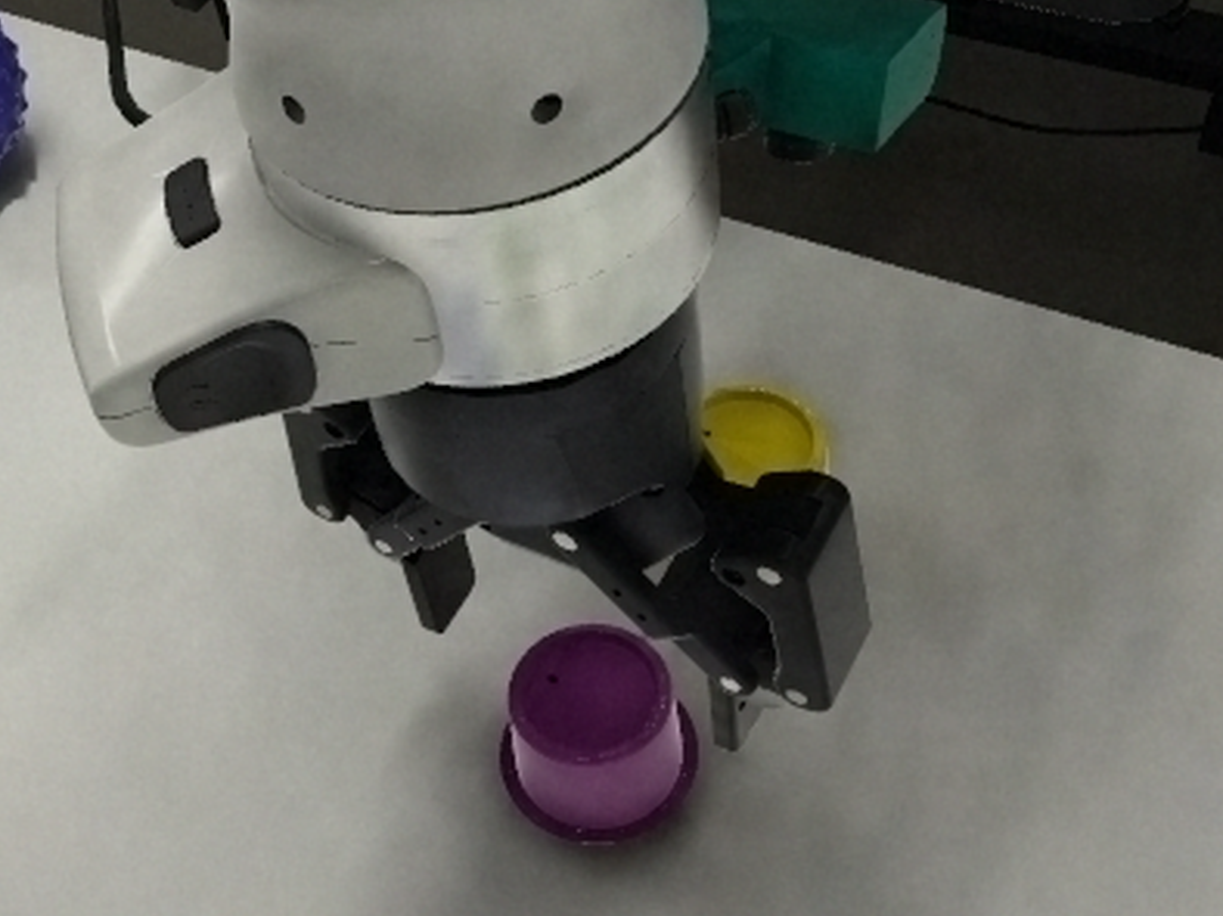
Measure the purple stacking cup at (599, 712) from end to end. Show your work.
Actual size ~ 6.4 cm
Edges: (599, 624), (599, 843)
Size in pixels = 843 - 624 = 219 px
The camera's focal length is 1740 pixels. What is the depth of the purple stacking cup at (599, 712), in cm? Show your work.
Distance = focal length * actual size / size in pixels = 1740 * 6.4 / 219 = 50.8 cm
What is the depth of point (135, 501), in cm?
62.4
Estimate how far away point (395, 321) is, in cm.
31.1
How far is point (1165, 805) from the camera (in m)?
0.500
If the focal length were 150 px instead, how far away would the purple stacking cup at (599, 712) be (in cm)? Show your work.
Distance = focal length * actual size / size in pixels = 150 * 6.4 / 219 = 4.4 cm
